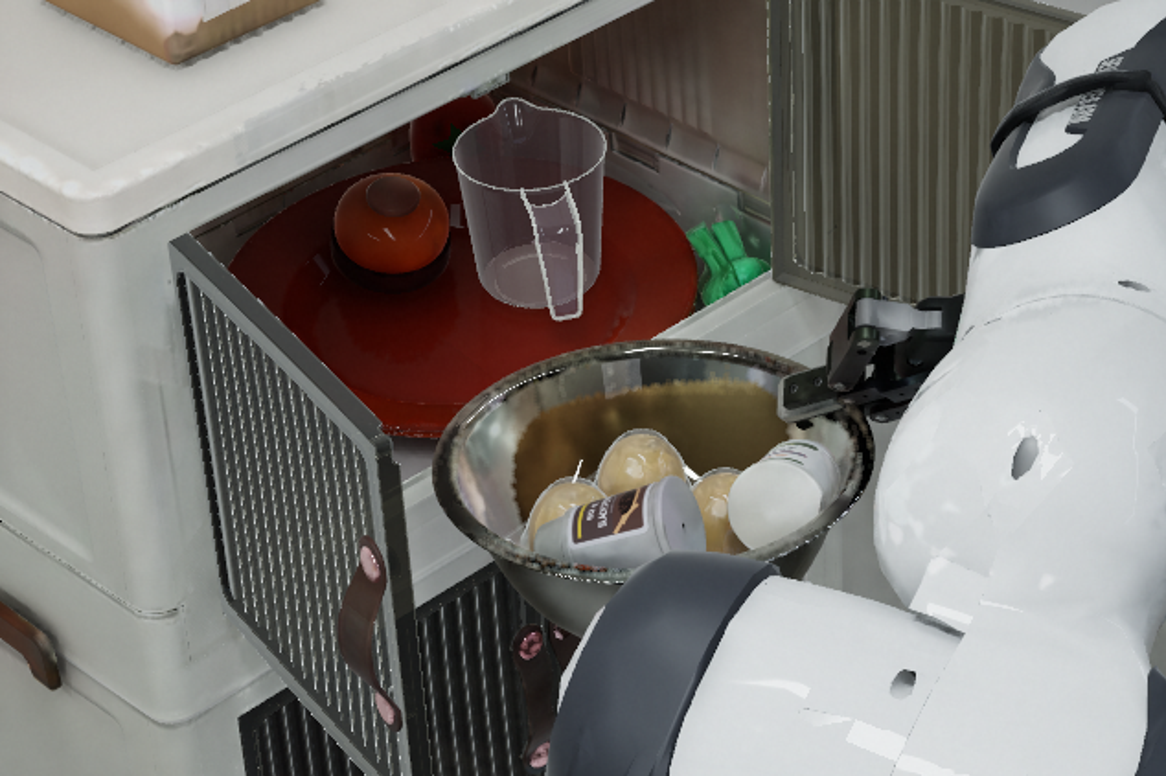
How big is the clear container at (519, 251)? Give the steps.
Actual size ≈ 11.1 cm
Edge pixels: (521, 306), (531, 105)
Size in pixels = √((531 − 521)² + (306 − 105)²) = 201 px
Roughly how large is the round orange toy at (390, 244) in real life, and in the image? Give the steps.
Actual size ≈ 6.6 cm
Edge pixels: (390, 172), (390, 293)
Size in pixels = 293 − 172 = 121 px
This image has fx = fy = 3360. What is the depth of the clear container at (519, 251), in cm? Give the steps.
Distance from the camera = focal length × actual size ÷ size in pixels = 3360 × 11.1 ÷ 201 = 185.6 cm
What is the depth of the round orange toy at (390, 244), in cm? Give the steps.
Distance from the camera = focal length × actual size ÷ size in pixels = 3360 × 6.6 ÷ 121 = 183.3 cm
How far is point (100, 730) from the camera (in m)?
1.620
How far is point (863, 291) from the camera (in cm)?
147.2
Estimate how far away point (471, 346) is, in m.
1.796
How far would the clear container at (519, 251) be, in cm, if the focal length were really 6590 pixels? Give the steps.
Distance from the camera = focal length × actual size ÷ size in pixels = 6590 × 11.1 ÷ 201 = 363.9 cm
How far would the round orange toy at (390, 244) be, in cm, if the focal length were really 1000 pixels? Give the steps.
Distance from the camera = focal length × actual size ÷ size in pixels = 1000 × 6.6 ÷ 121 = 54.5 cm
